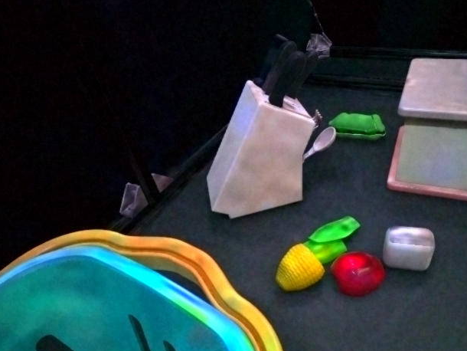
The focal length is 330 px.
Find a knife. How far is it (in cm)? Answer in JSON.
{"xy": [298, 60], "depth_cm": 29.4}
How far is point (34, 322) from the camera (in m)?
0.204
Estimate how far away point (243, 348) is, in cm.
14.4
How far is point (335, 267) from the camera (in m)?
0.312
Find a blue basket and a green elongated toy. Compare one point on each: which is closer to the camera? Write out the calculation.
Blue basket: at (89, 281), depth ≈ 20.8 cm
Green elongated toy: at (362, 120), depth ≈ 48.1 cm
Comparison: 20.8 < 48.1
Closer: blue basket
